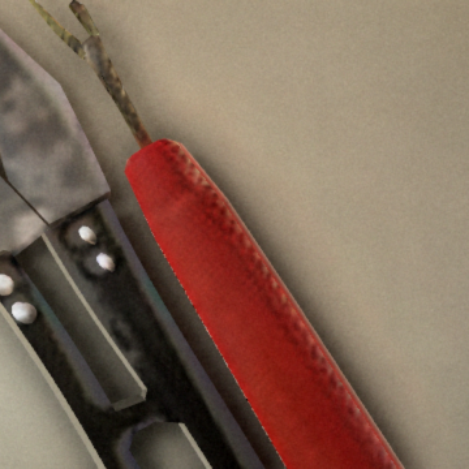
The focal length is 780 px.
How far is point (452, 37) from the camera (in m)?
0.118
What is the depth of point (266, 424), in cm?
10.8
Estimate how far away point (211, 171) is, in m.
0.119
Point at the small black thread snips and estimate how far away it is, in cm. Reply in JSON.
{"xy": [116, 292], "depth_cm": 11.2}
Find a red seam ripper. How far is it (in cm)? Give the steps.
Pixel: (301, 370)
Endpoints: (169, 265), (240, 218)
Apparent size = √((240 - 169)² + (265 - 218)²) = 85 px
Physical size ≈ 1.2 cm
Depth = focal length · physical size / apparent size = 780 · 1.2 / 85 = 11.0 cm
